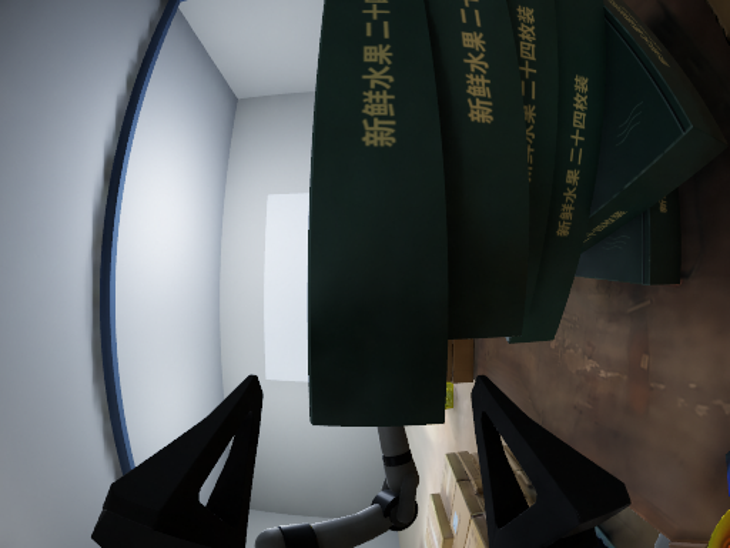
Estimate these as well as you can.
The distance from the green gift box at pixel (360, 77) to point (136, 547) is 21 cm.
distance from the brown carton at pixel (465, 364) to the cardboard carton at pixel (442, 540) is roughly 128 cm
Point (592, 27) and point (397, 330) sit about 33 cm from each other.
